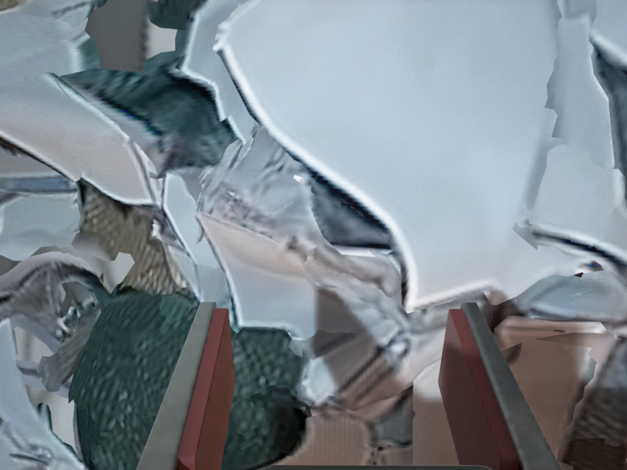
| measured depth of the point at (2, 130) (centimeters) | 22.7 |
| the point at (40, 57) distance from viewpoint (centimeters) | 24.9 |
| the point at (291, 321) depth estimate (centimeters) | 20.2 |
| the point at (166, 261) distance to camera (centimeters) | 24.0 |
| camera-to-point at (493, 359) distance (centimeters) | 11.1 |
